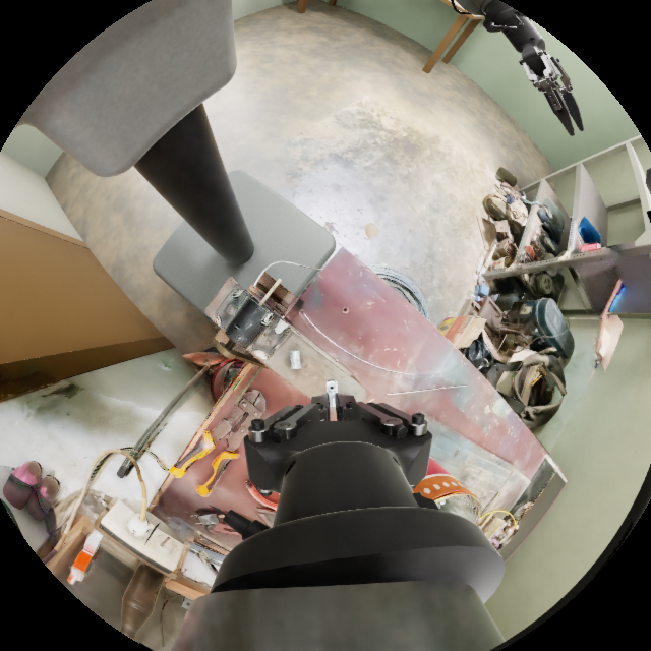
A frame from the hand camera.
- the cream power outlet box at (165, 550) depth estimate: 0.231 m
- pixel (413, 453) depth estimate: 0.098 m
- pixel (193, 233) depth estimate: 0.873 m
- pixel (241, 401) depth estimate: 0.333 m
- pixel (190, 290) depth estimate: 0.881 m
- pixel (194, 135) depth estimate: 0.231 m
